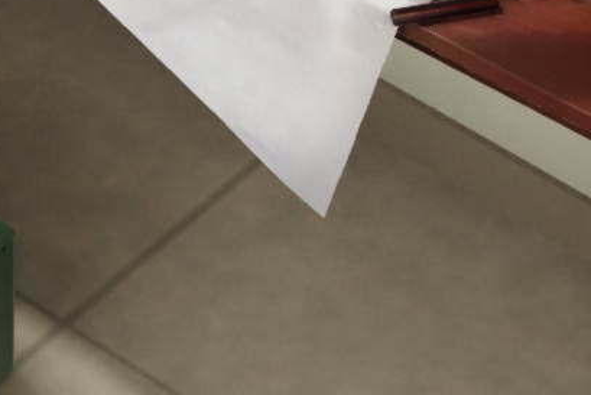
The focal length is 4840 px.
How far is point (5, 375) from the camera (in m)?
4.92
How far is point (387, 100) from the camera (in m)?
5.20
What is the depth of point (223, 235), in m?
5.14
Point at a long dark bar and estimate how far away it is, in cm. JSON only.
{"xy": [411, 13], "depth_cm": 428.5}
